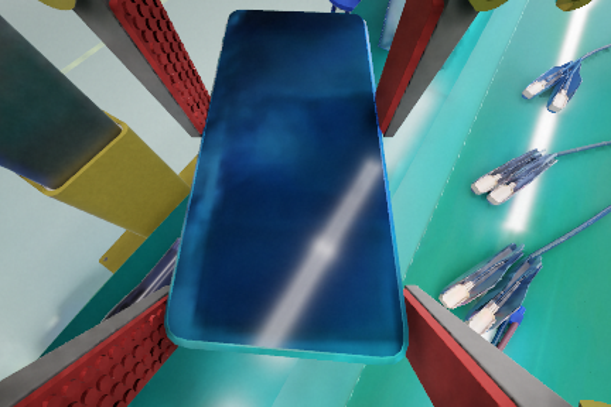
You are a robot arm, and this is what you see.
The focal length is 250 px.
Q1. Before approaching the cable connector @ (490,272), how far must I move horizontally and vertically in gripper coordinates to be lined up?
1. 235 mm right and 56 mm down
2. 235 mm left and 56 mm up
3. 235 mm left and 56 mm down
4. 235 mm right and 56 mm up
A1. 1

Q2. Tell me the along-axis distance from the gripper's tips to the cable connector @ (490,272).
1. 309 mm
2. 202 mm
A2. 2

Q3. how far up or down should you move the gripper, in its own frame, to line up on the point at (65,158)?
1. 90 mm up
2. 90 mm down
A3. 1

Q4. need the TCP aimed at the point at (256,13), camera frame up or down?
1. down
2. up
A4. 2

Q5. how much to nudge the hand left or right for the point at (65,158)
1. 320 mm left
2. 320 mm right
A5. 1

